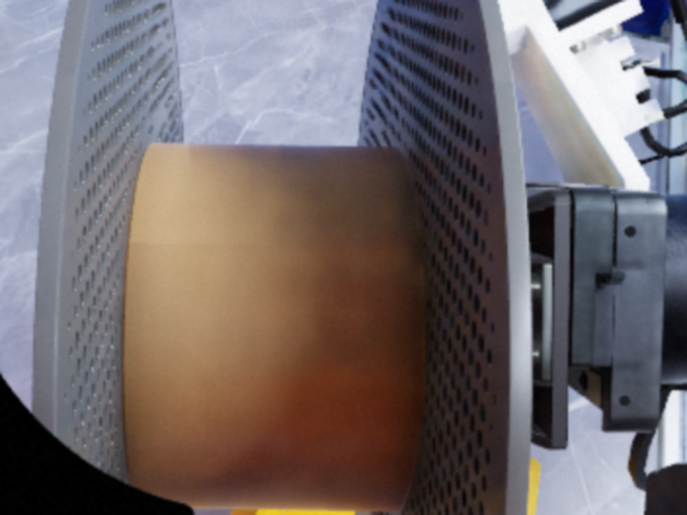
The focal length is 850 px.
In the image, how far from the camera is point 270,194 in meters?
0.179

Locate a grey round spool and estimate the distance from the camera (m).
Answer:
(280,299), 0.168 m

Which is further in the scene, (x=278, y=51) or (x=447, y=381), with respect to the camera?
(x=278, y=51)

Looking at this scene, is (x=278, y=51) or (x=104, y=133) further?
(x=278, y=51)

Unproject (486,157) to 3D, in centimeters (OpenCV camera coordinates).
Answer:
(2.1, -1.5, 12.9)

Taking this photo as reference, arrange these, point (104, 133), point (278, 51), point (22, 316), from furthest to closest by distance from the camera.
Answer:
point (278, 51) > point (22, 316) > point (104, 133)

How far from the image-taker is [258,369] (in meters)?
0.168

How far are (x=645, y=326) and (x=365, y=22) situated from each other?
0.547m

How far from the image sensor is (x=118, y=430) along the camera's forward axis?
0.164 metres

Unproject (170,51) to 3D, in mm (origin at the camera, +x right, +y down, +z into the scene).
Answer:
(-52, -62, 250)

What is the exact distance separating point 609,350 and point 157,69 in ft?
0.457

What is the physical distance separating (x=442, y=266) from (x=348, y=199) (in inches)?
1.22

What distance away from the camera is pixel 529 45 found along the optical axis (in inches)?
10.18

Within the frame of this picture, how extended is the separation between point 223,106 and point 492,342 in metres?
0.541

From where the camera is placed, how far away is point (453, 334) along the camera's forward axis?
14.8 cm

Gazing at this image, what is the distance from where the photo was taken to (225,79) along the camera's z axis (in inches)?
25.98

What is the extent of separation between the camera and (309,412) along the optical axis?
0.171 m

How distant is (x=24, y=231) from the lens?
1.774 ft
